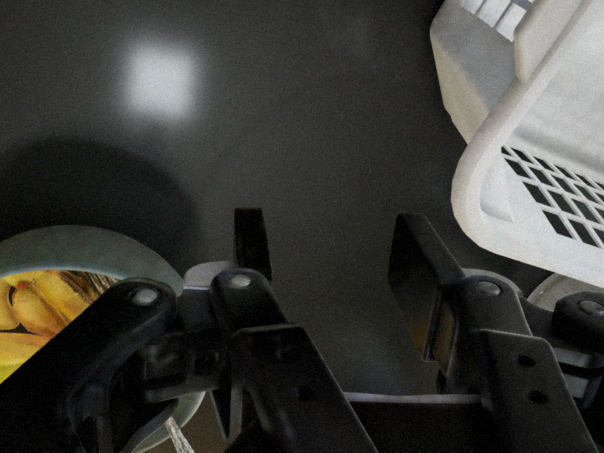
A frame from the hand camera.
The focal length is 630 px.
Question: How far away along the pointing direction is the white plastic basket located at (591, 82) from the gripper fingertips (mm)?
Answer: 170 mm more.

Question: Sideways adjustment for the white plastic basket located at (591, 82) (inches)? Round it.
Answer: 6 in right or so.

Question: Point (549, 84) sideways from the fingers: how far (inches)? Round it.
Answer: Close to 5 in right.

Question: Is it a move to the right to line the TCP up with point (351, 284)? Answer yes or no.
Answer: yes

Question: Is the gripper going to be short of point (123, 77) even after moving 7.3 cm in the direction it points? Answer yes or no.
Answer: yes

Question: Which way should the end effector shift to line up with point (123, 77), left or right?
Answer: It's left for point (123, 77).

